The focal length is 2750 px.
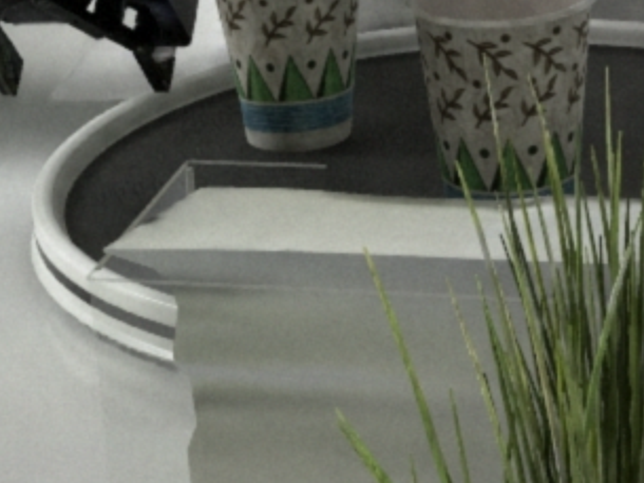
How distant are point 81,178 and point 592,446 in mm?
840

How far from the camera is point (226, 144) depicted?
144.5cm

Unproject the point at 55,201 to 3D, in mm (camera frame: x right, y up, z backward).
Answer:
(-132, 20, -1362)

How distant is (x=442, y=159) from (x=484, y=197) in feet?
0.096

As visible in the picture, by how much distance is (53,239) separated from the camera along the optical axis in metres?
1.298

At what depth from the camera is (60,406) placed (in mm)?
1196

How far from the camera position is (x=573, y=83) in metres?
1.257

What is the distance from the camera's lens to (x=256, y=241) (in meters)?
0.864

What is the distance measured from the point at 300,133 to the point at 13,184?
0.532 ft

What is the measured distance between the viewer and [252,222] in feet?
2.910

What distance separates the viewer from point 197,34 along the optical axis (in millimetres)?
1676

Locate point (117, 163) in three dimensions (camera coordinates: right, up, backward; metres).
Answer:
(-0.107, 0.041, -1.430)

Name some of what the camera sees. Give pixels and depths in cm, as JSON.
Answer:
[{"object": "paper cup", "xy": [273, 32], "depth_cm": 138.9}]

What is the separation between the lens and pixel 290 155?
4.665 ft
